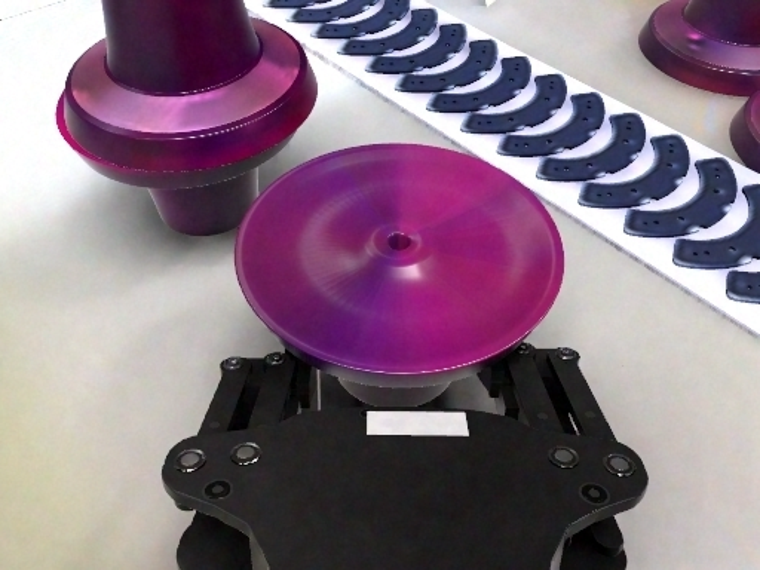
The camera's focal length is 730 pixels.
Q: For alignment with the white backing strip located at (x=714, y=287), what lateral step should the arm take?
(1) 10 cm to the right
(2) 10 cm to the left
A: 1
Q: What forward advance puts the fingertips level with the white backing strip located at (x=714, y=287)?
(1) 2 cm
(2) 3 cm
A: 2
